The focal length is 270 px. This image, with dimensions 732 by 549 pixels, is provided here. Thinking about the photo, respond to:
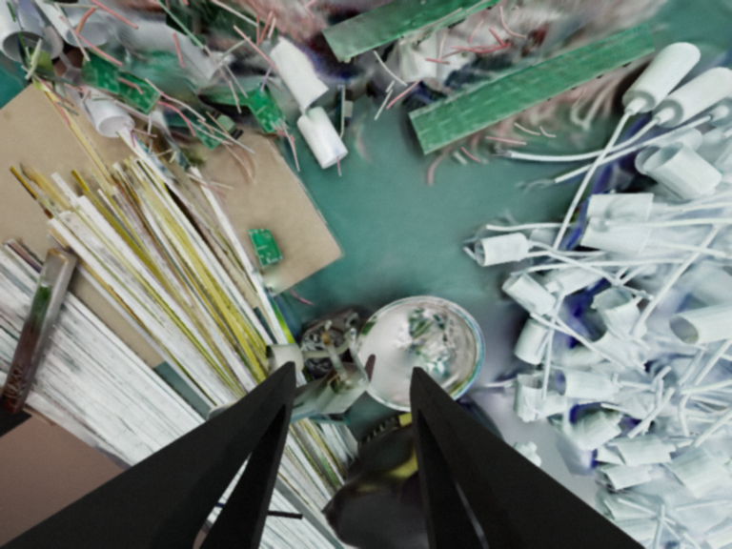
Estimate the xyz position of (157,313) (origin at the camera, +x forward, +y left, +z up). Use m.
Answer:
(0.273, 0.212, -0.039)

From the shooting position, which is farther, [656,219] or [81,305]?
[81,305]

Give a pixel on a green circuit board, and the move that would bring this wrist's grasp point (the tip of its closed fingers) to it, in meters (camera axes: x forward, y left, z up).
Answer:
(264, 247), offset (0.153, 0.093, 0.067)

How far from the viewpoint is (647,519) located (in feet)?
1.143

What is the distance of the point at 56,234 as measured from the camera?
10.28 inches

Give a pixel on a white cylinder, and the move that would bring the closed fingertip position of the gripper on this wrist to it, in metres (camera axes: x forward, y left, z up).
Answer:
[670,66], offset (0.106, -0.245, 0.205)

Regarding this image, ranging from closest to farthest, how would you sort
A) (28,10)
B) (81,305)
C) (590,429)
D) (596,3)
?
1. (28,10)
2. (596,3)
3. (81,305)
4. (590,429)

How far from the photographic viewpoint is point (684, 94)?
21.9 cm

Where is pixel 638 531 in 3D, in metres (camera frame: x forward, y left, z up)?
(0.348, -0.353, -0.333)

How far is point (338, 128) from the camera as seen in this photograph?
9.18 inches

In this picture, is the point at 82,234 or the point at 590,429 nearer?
the point at 82,234

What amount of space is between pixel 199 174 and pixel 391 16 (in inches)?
7.88

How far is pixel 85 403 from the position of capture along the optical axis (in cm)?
31.4

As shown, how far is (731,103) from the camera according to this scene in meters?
0.226

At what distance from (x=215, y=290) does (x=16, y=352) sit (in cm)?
21.8

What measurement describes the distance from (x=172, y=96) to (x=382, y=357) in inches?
11.81

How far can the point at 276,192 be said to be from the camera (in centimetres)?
25.7

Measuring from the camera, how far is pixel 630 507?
13.85 inches

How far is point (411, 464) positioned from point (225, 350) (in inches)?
10.27
